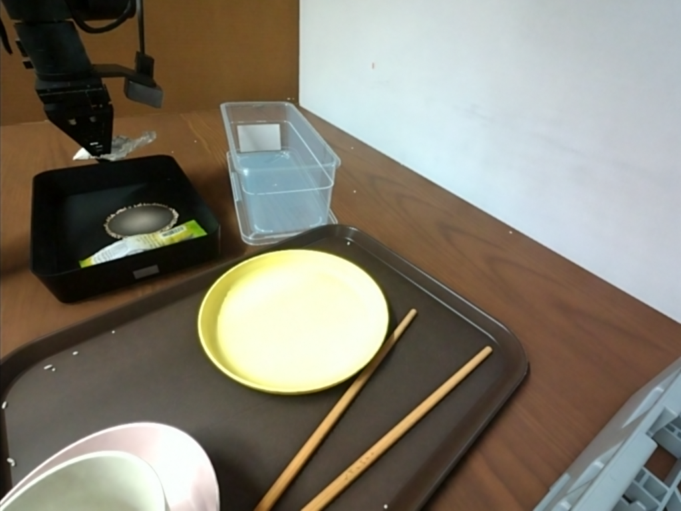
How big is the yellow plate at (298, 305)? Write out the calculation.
True span ≈ 18.4 cm
Opposite edges: (199, 322), (387, 322)
Span in the image = 387 − 199 = 188 px
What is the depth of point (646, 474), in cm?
24.3
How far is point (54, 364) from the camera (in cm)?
29.2
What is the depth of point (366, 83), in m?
0.748
